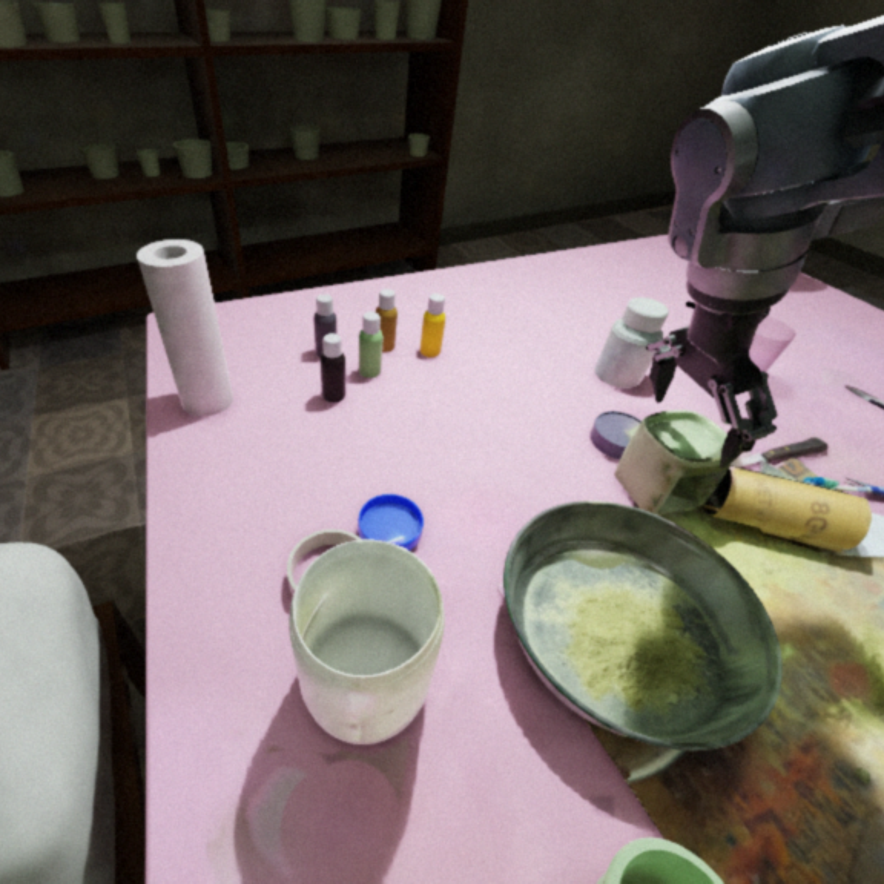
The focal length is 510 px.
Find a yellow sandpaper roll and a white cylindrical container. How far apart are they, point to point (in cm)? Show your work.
Yellow sandpaper roll: pixel (768, 510), depth ≈ 53.0 cm
White cylindrical container: pixel (353, 648), depth ≈ 44.9 cm
Gap across the image ≈ 44.3 cm
Depth gap = 53.0 - 44.9 = 8.1 cm
Distance = sqrt(gap across the image^2 + depth gap^2) = sqrt(44.3^2 + 8.1^2) = 45.0 cm
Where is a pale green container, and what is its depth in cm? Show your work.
Position in the image: (668, 462)
Edges: (631, 437), (714, 487)
Apparent size = sqrt((714 - 631)^2 + (487 - 437)^2) = 97 px
Real size ≈ 10.2 cm
Distance = focal length * real size / apparent size = 510 * 10.2 / 97 = 53.6 cm
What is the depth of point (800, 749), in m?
0.405
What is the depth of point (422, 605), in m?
0.407
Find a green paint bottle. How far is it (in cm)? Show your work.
Position in the image: (366, 370)
Edges: (369, 377), (372, 311)
Apparent size = sqrt((372 - 369)^2 + (377 - 311)^2) = 66 px
Real size ≈ 9.5 cm
Distance = focal length * real size / apparent size = 510 * 9.5 / 66 = 73.4 cm
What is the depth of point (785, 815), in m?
0.373
